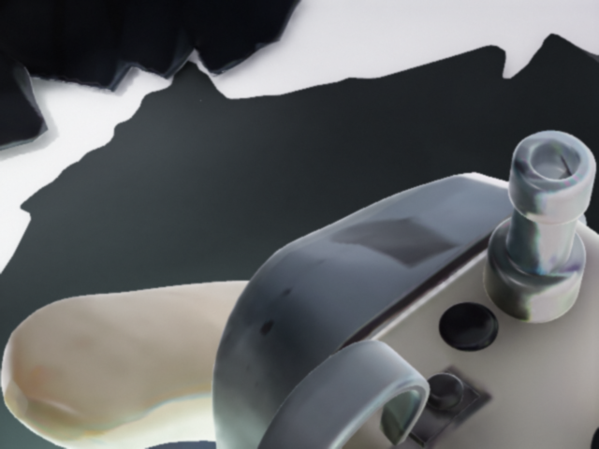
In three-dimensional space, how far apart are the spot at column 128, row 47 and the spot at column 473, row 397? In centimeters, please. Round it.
41
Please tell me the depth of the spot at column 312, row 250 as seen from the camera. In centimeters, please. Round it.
30
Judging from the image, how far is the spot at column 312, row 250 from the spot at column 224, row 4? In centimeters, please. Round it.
37
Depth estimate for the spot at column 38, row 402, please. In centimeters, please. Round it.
32
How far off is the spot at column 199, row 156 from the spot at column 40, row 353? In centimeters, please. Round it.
27
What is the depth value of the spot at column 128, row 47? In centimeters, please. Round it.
65
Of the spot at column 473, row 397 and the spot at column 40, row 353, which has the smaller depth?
spot at column 473, row 397
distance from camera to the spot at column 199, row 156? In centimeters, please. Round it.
60
